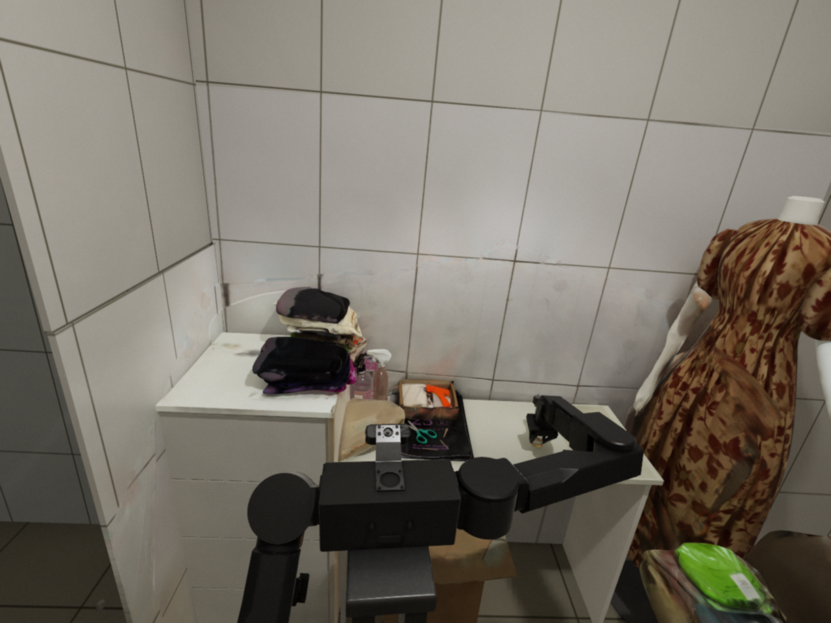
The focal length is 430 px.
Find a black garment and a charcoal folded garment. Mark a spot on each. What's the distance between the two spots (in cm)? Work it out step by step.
Black garment: pixel (294, 349), depth ≈ 131.6 cm
Charcoal folded garment: pixel (311, 309), depth ≈ 136.7 cm
Gap in the image plane ≈ 12.7 cm
Depth gap = 136.7 - 131.6 = 5.1 cm
Total distance = √(gap in the image plane² + depth gap²) = √(12.7² + 5.1²) = 13.7 cm
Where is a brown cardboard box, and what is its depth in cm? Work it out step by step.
Location: (408, 410)
Opposite edges: (399, 399), (456, 399)
Apparent span = 456 - 399 = 57 px
Real span ≈ 20.9 cm
Distance from the camera = focal length × real span / apparent span = 430 × 20.9 / 57 = 157.7 cm
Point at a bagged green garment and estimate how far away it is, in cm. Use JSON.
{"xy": [711, 568], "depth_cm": 124.6}
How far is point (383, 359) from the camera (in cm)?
150.2
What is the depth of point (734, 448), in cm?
128.0
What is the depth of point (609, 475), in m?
0.965
